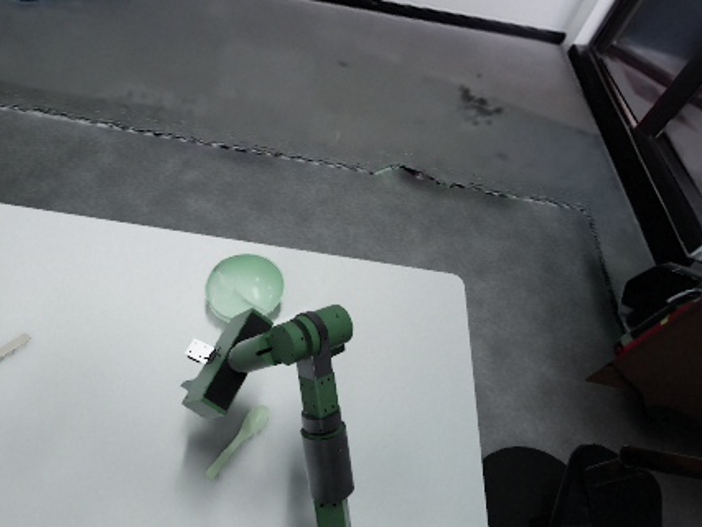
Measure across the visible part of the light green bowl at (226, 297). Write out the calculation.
True size: about 16.3 cm
Opposite edges: (204, 293), (284, 279)
Apparent size = sqrt((284 - 204)^2 + (293 - 279)^2) = 81 px
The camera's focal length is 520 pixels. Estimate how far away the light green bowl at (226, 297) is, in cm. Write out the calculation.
Distance from the camera = focal length * true size / apparent size = 520 * 16.3 / 81 = 104.6 cm
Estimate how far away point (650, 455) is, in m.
1.116
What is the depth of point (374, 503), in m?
0.911
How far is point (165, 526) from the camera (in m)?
0.838
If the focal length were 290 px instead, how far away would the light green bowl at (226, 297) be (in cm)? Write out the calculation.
Distance from the camera = focal length * true size / apparent size = 290 * 16.3 / 81 = 58.4 cm
